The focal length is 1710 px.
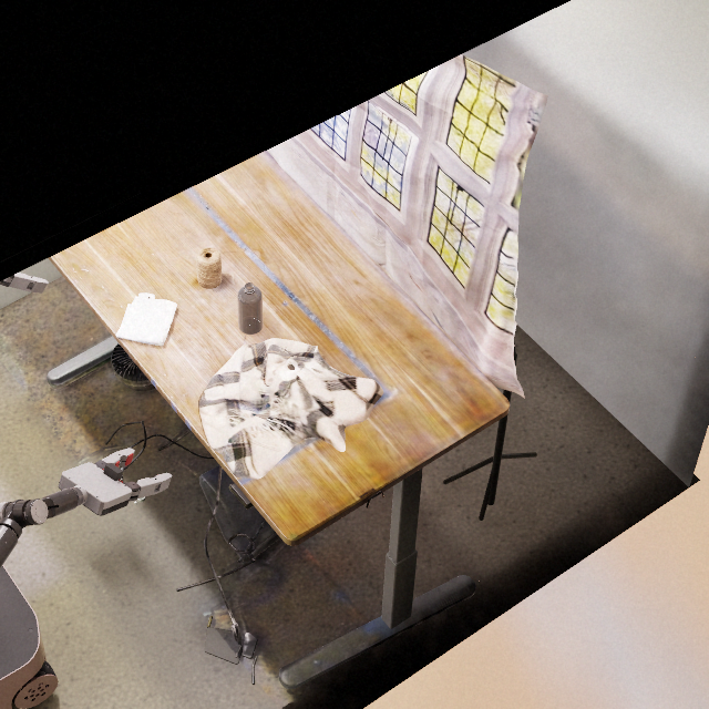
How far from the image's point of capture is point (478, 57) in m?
5.270

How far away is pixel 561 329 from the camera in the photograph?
562.9cm

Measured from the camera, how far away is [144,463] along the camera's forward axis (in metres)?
5.447

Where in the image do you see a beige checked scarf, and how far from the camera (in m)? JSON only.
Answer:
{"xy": [263, 394], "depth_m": 4.507}

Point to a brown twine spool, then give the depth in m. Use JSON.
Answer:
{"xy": [212, 263], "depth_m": 4.691}

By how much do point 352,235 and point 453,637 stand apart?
1234 mm

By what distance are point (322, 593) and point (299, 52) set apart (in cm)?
249.3

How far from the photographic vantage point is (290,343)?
15.118 feet

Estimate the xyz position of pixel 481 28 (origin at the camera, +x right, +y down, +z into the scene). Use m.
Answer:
(0.229, -0.589, 3.080)

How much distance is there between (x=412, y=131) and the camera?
4.354m

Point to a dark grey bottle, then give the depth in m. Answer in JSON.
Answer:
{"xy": [252, 312], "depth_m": 4.589}

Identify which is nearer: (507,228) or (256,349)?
(507,228)

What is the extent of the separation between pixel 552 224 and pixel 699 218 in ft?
2.359

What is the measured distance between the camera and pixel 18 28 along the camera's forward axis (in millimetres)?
3028

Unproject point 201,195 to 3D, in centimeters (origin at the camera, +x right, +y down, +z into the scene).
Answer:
(-44.9, -46.5, 499.5)

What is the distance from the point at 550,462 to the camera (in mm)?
5488

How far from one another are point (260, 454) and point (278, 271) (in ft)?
2.123

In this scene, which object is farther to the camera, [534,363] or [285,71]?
[534,363]

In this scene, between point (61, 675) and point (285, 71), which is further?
point (61, 675)

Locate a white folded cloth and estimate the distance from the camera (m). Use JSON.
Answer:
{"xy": [153, 324], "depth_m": 4.662}

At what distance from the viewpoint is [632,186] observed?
4.926 meters
